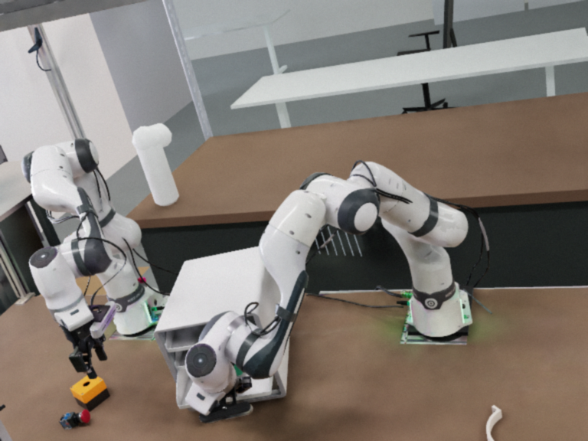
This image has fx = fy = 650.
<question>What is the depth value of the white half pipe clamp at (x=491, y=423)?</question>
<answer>approximately 1.51 metres</answer>
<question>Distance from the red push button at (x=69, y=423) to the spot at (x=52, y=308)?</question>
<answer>approximately 0.48 metres</answer>
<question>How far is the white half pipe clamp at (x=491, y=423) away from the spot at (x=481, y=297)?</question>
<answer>approximately 0.53 metres</answer>
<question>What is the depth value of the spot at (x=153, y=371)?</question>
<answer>approximately 2.02 metres</answer>
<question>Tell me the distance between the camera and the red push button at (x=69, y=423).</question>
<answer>approximately 1.85 metres</answer>
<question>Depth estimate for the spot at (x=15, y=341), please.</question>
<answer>approximately 2.37 metres</answer>
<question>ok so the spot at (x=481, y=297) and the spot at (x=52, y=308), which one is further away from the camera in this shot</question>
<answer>the spot at (x=481, y=297)</answer>
